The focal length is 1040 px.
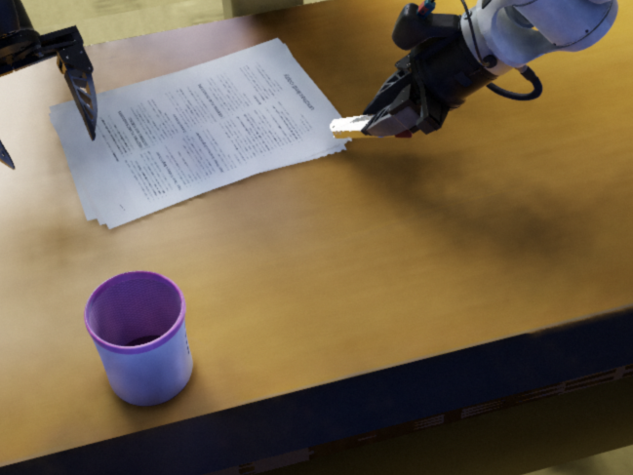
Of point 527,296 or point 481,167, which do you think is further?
point 481,167

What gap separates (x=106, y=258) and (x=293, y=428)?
282 mm

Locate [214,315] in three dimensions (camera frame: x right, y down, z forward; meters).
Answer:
(-0.101, 0.077, 1.036)

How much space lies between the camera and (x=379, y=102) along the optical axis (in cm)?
114.5

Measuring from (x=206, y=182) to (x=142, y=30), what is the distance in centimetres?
154.9

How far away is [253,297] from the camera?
104.9 centimetres

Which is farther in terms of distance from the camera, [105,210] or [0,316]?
[105,210]

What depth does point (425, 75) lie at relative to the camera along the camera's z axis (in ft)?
3.447

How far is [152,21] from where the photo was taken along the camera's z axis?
2.621 m

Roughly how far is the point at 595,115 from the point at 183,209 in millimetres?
486

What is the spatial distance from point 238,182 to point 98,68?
26.8cm

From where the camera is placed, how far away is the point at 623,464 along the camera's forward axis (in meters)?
1.791

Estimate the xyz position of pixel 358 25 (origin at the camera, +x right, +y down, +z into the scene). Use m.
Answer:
(0.053, -0.269, 1.327)

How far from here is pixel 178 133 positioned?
1.203m

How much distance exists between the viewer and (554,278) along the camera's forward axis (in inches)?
41.51

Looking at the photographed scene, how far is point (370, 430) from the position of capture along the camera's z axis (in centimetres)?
94.9

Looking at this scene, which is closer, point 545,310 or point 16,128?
point 545,310
